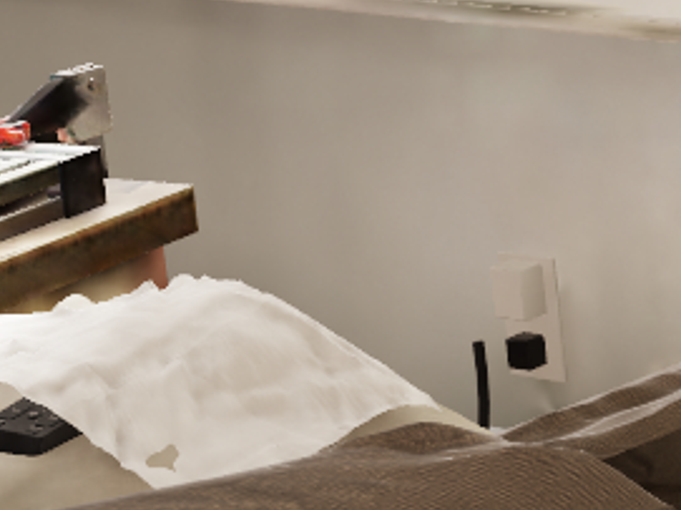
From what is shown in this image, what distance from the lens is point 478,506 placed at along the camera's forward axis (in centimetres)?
175.7

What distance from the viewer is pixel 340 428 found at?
2260mm

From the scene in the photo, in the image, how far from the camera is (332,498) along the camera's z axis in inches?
68.64

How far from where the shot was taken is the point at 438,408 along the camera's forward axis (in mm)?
2307

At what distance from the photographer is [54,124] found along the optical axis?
115.95 inches

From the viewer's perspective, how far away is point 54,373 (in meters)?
2.241

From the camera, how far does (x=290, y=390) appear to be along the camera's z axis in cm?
228.3

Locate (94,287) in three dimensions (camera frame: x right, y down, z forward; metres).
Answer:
(-0.157, 0.021, 2.870)

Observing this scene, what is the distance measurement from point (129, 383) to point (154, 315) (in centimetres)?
7.7

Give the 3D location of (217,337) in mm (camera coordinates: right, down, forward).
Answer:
(-63, 42, 2302)

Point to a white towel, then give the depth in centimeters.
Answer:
(270, 363), 229.7 centimeters

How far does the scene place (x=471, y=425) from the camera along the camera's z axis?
234.7cm
